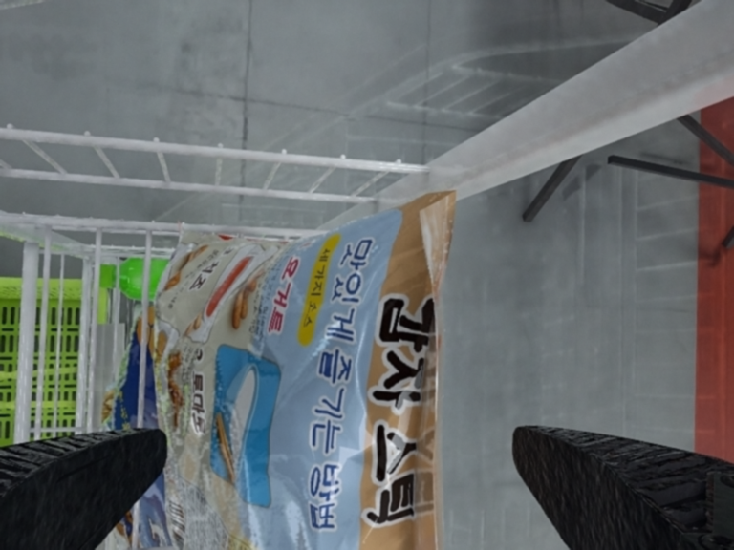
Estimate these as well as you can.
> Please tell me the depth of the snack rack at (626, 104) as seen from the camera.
Approximately 0.13 m.
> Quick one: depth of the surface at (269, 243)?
The camera is 0.20 m from the surface at (269, 243).
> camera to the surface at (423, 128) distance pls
It's roughly 1.32 m from the lens.
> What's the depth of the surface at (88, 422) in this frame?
The depth is 0.29 m.
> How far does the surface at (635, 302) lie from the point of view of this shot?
About 1.45 m.
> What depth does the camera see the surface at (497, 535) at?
Around 1.33 m.
